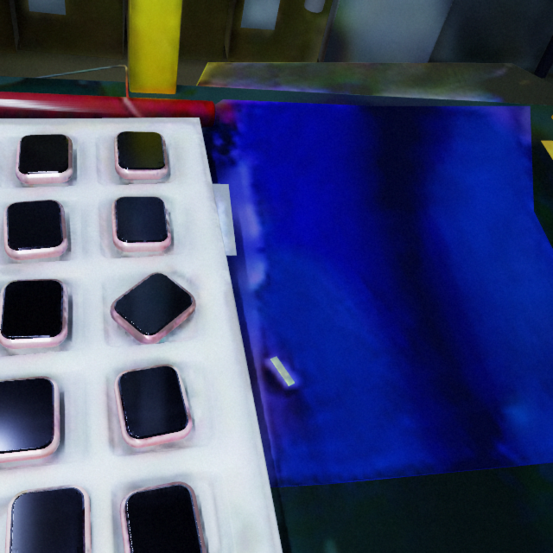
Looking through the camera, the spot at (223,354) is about 14.6 in away.
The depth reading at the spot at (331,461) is 15.3 in.
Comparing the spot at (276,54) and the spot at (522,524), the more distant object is the spot at (276,54).
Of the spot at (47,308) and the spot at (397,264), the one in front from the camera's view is the spot at (47,308).
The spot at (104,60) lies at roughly 67.2 in from the camera.
